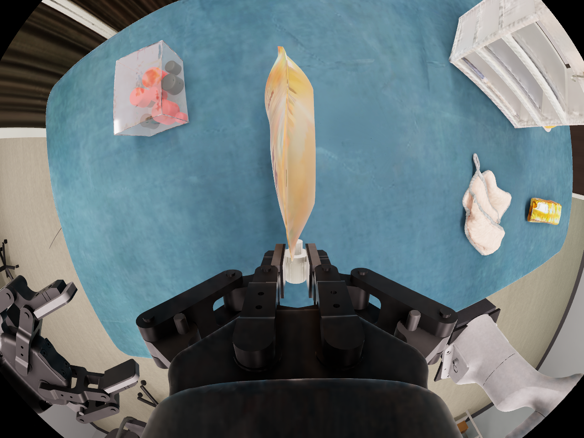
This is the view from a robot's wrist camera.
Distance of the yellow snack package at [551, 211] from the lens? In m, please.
0.280 m
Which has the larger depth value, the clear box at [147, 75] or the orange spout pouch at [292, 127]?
The clear box
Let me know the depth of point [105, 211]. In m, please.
0.320 m
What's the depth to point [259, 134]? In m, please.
0.296 m
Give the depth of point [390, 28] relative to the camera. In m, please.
0.251 m
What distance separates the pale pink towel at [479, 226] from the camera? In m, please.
0.292 m
